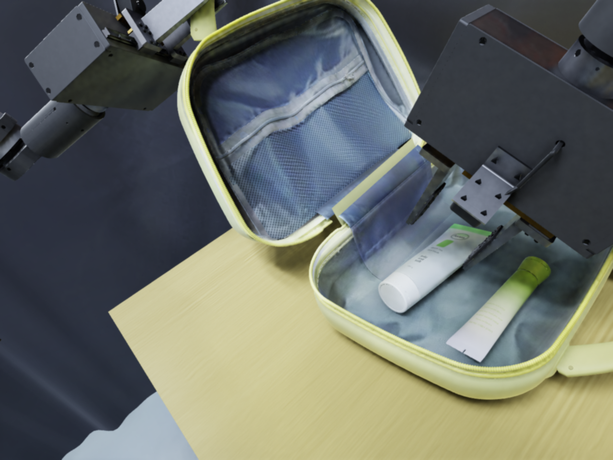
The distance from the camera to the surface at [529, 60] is 219 millimeters.
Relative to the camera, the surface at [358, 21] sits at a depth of 492 millimeters.
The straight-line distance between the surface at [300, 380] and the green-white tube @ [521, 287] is 230 millimeters.
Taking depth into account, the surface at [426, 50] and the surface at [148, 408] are 1290 millimeters apart.
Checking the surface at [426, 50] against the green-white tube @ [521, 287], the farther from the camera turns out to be the surface at [426, 50].
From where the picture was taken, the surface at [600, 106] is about 208 millimeters away.
